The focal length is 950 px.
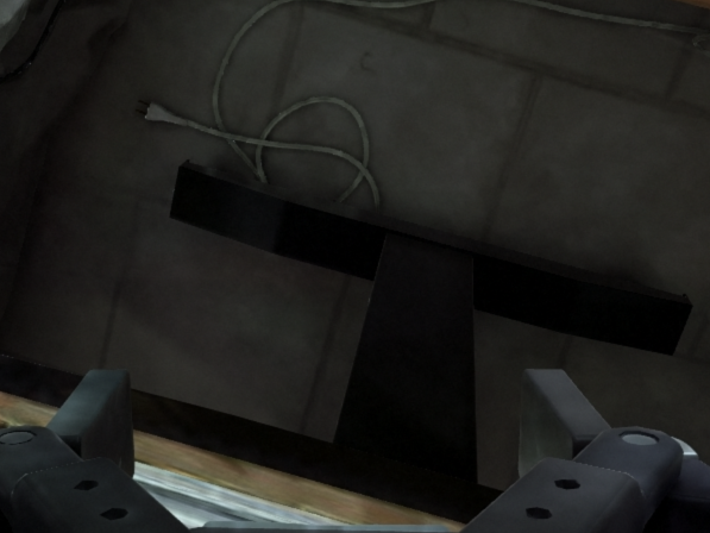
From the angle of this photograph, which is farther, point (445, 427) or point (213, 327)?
point (213, 327)

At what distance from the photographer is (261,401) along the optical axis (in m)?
1.334

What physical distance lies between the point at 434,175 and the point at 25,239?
0.569 m

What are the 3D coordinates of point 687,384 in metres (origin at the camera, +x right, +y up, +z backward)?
(0.434, -0.154, -1.257)

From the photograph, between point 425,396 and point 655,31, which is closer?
point 425,396

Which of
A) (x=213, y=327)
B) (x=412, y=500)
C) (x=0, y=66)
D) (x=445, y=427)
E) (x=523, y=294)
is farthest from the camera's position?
(x=213, y=327)

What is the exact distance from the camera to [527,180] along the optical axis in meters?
1.190

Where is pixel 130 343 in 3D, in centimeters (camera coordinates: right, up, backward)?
(-31.8, -10.9, -132.7)

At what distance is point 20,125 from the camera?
990 millimetres

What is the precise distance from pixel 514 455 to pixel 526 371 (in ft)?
3.879

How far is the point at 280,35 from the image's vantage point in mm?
1162

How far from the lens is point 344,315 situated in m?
1.277

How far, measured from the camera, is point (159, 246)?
127.3cm

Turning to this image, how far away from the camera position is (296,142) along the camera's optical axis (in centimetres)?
120.5

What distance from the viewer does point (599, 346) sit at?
4.109 feet

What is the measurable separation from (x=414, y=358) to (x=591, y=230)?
19.51 inches

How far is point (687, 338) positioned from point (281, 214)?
55.5 cm
